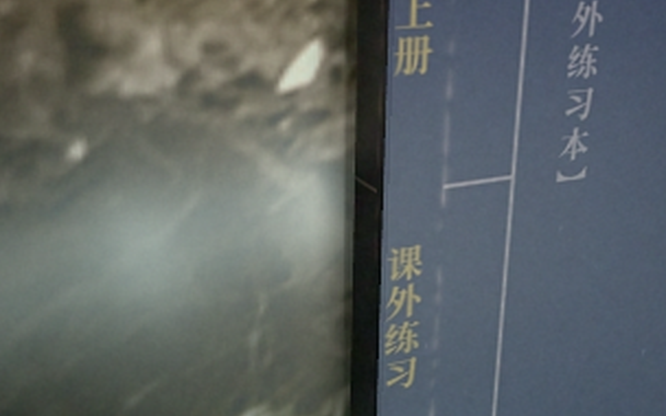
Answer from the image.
depth of point x=399, y=307
~106 millimeters
Tell me if point x=145, y=384 is beyond 200 millimeters from the camera. (yes/no)
no
Please tell me the depth of point x=226, y=364 as seen from the camera.
~107 millimeters
Along the viewing direction, how far away is point x=7, y=320?
~92 millimeters
Point x=259, y=125 is how far from the camera?
~99 millimeters
What's the camera depth reading for point x=209, y=244?
~101 millimeters
